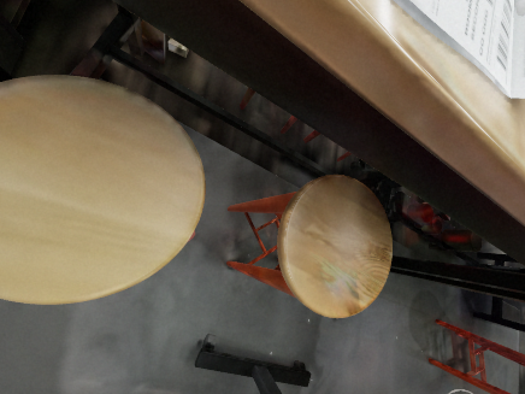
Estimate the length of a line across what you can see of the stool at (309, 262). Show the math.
True size ≈ 26.9 cm
Endpoints: (309, 181), (309, 309)
Size in the image = 309 − 181 = 128 px
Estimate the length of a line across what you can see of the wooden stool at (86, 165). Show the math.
True size ≈ 32.5 cm
Endpoints: (86, 77), (86, 301)
Size in the image = 301 − 77 = 224 px
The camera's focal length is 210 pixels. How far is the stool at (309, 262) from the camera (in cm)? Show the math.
Depth = focal length × true size ÷ size in the image = 210 × 26.9 ÷ 128 = 44.1 cm
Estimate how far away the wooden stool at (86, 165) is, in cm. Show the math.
Depth = focal length × true size ÷ size in the image = 210 × 32.5 ÷ 224 = 30.5 cm
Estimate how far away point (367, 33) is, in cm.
11.5
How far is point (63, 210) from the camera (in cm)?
28.2
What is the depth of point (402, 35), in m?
0.120
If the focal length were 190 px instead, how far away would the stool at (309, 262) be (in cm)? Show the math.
Depth = focal length × true size ÷ size in the image = 190 × 26.9 ÷ 128 = 39.9 cm
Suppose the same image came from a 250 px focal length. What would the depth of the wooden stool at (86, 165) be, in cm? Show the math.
Depth = focal length × true size ÷ size in the image = 250 × 32.5 ÷ 224 = 36.3 cm
